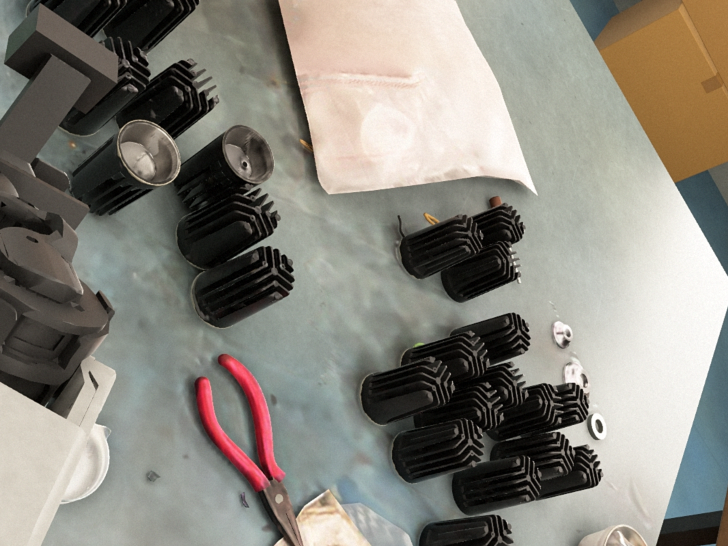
Question: In the real world, how wide is the heat sink at (459, 448)? (in millimeters) Reply in plain English.
Answer: Side to side, the width of the heat sink at (459, 448) is about 46 mm.

Question: Need the heat sink at (459, 448)'s length. (in millimeters) Reply in plain English.
Answer: Tip to tip, the heat sink at (459, 448) measures about 85 mm.

